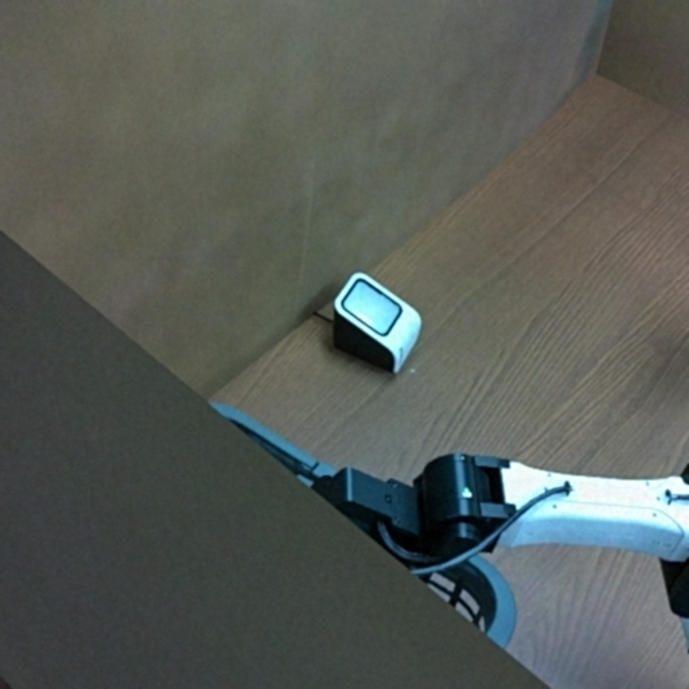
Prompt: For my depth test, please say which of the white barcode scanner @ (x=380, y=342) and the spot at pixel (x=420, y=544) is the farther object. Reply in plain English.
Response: The white barcode scanner @ (x=380, y=342) is the farther one.

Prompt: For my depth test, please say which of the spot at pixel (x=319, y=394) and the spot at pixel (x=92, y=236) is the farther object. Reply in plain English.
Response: The spot at pixel (x=319, y=394) is the farther one.

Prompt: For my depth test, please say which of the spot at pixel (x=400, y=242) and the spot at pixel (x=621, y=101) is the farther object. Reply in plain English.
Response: The spot at pixel (x=621, y=101) is the farther one.

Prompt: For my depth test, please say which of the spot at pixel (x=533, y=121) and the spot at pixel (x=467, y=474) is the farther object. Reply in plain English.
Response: The spot at pixel (x=533, y=121) is the farther one.

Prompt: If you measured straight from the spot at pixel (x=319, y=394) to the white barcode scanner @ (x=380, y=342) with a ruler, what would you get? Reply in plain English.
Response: Close to 0.11 metres.

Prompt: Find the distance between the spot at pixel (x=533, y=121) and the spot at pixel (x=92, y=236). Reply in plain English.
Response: About 1.06 metres, straight-line.

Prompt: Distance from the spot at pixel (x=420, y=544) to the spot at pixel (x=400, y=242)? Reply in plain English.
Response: Around 0.94 metres.

